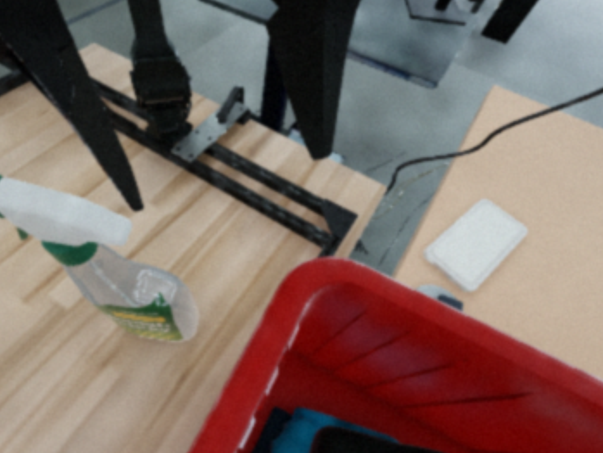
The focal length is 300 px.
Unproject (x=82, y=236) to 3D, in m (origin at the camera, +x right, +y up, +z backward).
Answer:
(-0.139, -0.006, -0.167)

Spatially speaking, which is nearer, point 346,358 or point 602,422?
point 602,422

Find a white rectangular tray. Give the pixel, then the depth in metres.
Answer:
(463, 268), 0.482 metres

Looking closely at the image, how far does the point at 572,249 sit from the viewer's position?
22.19 inches

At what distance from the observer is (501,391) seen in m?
0.227

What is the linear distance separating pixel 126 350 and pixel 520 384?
0.397 meters

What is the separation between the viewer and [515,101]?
793 millimetres

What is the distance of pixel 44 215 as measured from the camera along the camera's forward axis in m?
0.152

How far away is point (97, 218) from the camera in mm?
168

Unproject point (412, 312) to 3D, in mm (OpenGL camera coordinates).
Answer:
(68, -58, -207)

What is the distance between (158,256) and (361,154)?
1.631m

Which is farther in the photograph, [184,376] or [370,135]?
[370,135]

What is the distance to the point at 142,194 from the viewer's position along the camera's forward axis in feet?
1.599

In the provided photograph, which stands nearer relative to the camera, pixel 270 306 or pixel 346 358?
pixel 270 306

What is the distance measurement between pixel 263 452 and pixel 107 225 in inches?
10.51

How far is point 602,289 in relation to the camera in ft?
1.733

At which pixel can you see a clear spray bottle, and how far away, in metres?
[171, 301], 0.271 metres

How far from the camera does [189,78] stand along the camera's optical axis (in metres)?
0.469

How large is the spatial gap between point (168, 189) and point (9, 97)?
41.7 cm
